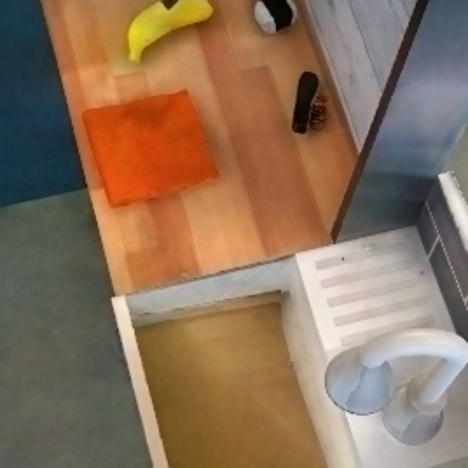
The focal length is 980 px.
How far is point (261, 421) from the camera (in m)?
0.93
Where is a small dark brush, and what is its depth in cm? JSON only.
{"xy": [304, 105], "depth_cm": 93.7}
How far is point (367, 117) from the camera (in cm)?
89.7
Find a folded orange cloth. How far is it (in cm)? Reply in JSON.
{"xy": [149, 144], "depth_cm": 92.0}
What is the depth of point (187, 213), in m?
0.91
